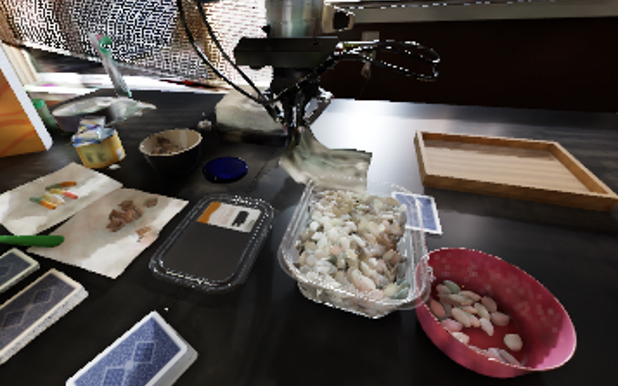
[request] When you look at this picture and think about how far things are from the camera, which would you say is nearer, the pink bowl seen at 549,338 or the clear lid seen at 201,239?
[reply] pink bowl
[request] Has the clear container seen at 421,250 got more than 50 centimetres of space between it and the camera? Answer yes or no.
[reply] No.
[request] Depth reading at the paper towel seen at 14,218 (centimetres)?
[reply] 37
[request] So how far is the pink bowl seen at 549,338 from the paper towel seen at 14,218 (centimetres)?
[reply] 69
